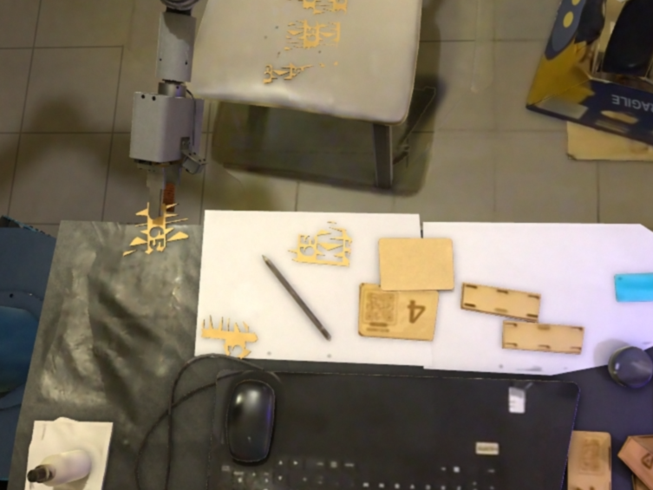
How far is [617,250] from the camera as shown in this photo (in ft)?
2.798

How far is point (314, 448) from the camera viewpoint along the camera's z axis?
81.9 centimetres

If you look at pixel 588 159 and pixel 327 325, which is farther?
pixel 588 159

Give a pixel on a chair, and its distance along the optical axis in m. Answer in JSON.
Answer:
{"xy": [376, 52], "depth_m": 1.283}

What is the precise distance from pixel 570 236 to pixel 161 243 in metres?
0.550

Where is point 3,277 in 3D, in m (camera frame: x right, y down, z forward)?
(-0.714, 0.073, 1.465)

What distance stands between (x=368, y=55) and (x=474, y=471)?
0.808 metres

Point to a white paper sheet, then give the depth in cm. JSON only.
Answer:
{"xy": [577, 262], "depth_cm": 85.5}

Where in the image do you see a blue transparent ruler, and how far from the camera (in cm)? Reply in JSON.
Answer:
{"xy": [651, 285], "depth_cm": 83.6}

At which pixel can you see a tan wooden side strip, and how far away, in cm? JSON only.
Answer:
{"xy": [494, 299], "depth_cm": 85.2}

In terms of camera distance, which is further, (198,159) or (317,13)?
(317,13)

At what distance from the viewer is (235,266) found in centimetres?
90.1

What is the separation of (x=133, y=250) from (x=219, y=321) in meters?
0.162

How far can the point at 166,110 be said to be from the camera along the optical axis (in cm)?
83.2

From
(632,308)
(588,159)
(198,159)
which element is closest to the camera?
(632,308)

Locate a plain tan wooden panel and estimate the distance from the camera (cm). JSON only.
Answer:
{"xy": [432, 267], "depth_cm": 86.8}

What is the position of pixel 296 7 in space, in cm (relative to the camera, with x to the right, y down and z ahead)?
(-6.0, -47.3, 132.0)

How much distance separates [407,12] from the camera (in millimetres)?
1300

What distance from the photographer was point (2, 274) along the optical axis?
1.467 meters

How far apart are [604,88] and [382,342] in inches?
40.31

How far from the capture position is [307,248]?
0.897 metres

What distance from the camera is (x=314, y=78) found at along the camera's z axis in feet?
4.219
